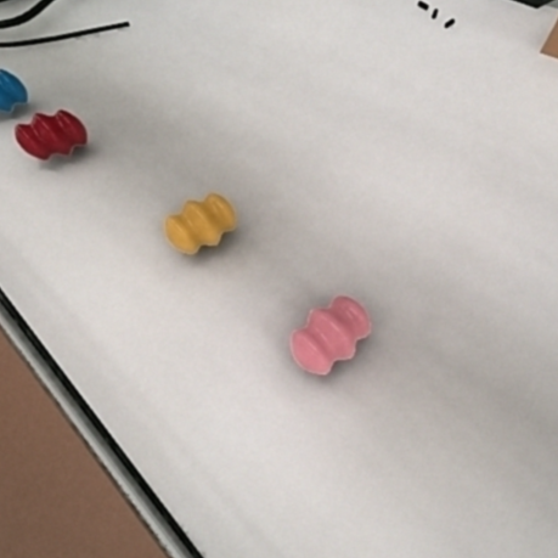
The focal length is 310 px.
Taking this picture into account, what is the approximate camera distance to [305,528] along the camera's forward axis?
4.44 inches

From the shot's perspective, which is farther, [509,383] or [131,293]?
[131,293]

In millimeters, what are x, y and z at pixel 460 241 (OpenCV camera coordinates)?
(111, -22, 172)

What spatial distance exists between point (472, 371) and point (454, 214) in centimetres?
10.1

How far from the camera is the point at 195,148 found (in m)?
0.238

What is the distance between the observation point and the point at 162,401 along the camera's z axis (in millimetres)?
144

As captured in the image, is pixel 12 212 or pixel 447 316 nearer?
pixel 447 316

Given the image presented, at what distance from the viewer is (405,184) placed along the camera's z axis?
202mm

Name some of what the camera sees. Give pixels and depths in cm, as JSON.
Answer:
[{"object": "pink ridged toy", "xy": [336, 323], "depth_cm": 12.4}, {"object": "red ridged toy", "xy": [61, 125], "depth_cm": 22.4}]

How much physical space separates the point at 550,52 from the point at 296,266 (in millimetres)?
366

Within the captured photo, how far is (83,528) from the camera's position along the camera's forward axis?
114 millimetres

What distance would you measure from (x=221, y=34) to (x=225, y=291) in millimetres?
308

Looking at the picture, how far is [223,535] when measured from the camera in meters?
0.116

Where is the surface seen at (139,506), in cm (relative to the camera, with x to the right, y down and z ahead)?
(-4.4, 7.7, 11.3)

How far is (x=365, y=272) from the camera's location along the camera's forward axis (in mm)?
168

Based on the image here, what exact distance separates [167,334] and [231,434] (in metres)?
0.057

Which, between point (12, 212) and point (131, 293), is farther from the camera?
point (12, 212)

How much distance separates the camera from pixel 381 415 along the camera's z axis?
129 mm
